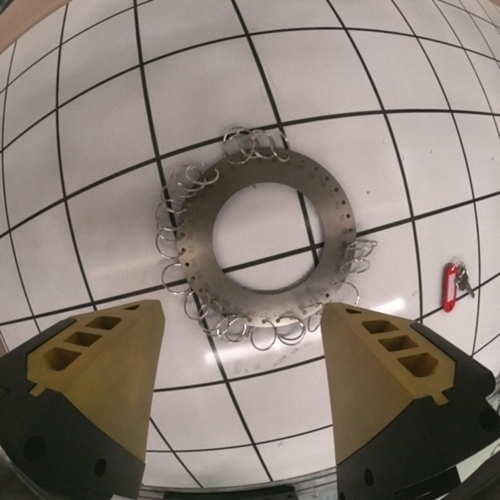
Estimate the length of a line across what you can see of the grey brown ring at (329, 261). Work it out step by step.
True span ≈ 14.4 cm
Edge pixels: (189, 292), (339, 183)
Apparent span = √((339 − 189)² + (292 − 183)²) = 185 px
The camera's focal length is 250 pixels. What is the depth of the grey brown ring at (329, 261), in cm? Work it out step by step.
Distance = focal length × true span / apparent span = 250 × 14.4 / 185 = 19.5 cm
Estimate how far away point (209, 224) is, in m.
0.180
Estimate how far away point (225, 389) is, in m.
0.204
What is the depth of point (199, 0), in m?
0.156
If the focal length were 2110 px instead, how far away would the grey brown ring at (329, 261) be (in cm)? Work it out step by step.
Distance = focal length × true span / apparent span = 2110 × 14.4 / 185 = 164.2 cm
